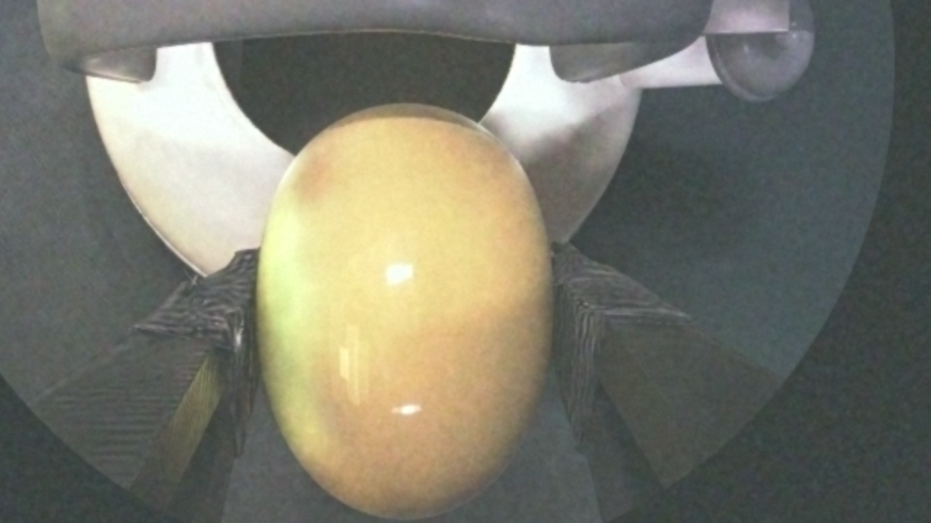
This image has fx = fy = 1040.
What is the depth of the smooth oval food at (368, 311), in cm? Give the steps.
Physical span ≈ 4.0 cm
Opposite edges: (256, 311), (553, 311)
Apparent span = 553 − 256 = 297 px
Distance from the camera = focal length × physical span ÷ apparent span = 1040 × 4.0 ÷ 297 = 14.0 cm
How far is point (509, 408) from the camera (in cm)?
13.4
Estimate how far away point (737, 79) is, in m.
0.186
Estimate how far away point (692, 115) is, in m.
0.249
